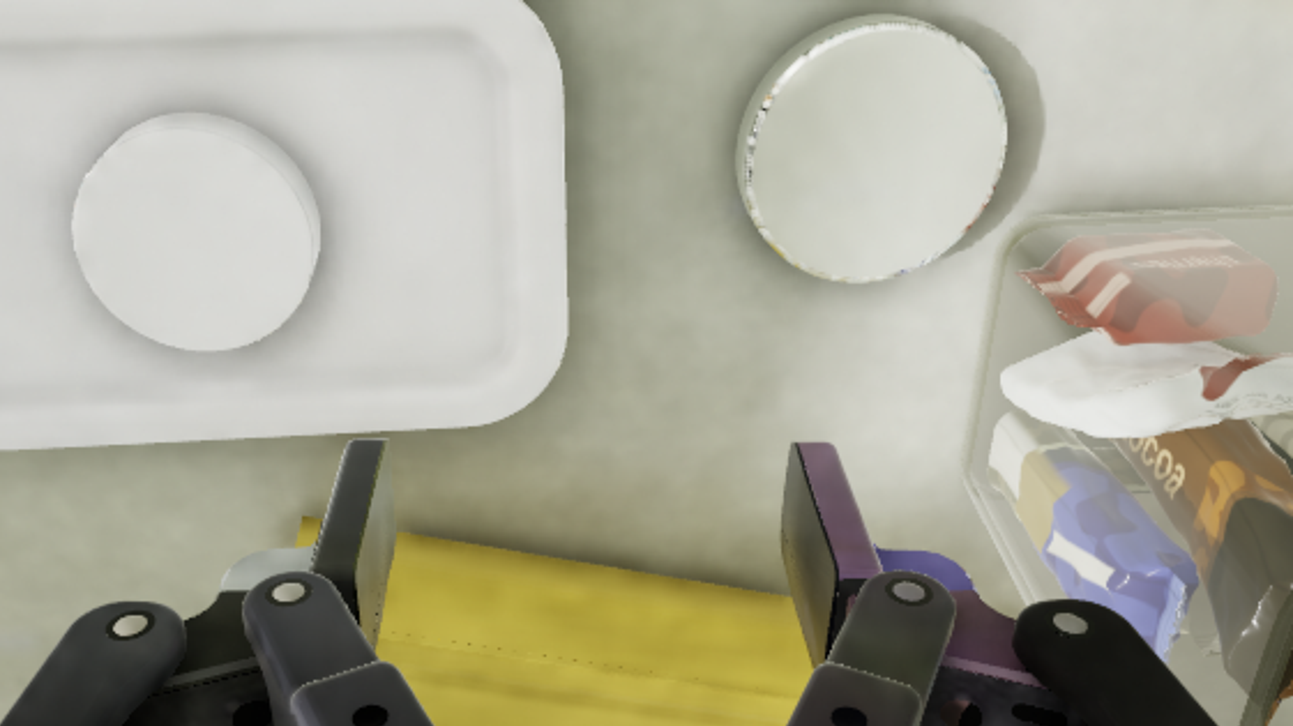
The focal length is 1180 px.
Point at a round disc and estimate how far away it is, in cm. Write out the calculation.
Position in the image: (856, 150)
Opposite edges: (771, 246), (969, 48)
Size in the image = sqrt((969 - 771)^2 + (246 - 48)^2) = 280 px
Real size: about 6.4 cm
Distance = focal length * real size / size in the image = 1180 * 6.4 / 280 = 27.0 cm
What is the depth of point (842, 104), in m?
0.278
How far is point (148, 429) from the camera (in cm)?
28.4
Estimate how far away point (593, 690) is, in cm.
31.2
